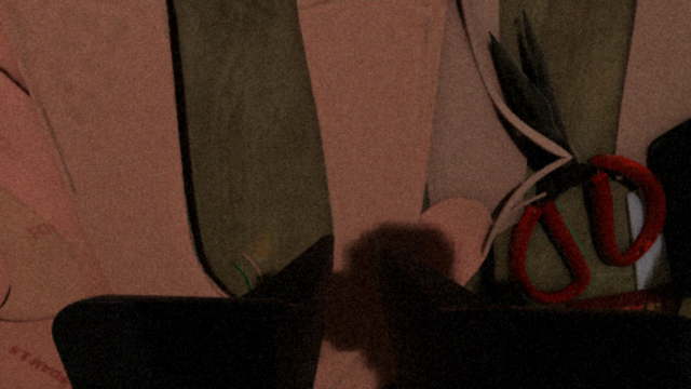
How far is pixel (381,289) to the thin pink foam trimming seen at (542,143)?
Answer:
Close to 13.6 centimeters.
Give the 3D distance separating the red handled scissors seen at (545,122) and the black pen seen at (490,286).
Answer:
Somewhere around 12.0 centimeters.
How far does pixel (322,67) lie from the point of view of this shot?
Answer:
The camera is 13.8 centimeters from pixel (322,67).
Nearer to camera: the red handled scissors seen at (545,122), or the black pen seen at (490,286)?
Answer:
The red handled scissors, I think.
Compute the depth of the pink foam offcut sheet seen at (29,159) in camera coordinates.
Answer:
It's about 13.7 centimeters away.
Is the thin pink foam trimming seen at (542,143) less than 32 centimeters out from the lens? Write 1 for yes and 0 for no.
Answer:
1
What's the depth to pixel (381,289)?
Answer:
Approximately 9.1 centimeters.
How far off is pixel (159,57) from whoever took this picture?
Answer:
Looks like 12.9 centimeters.
